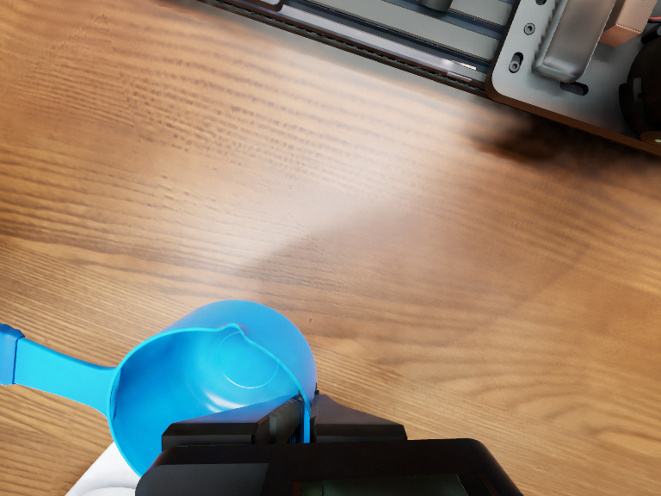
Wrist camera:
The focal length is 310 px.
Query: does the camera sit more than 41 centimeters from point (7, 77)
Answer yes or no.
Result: no
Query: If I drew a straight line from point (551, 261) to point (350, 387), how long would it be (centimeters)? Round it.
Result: ~18 centimeters
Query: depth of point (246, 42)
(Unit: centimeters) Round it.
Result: ~21 centimeters
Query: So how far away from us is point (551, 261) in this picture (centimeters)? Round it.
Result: ~23 centimeters
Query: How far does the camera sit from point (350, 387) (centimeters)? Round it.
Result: ~25 centimeters
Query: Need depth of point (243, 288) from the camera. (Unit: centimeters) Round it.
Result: ~24 centimeters
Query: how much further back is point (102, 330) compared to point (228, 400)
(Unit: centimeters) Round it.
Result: ~8 centimeters
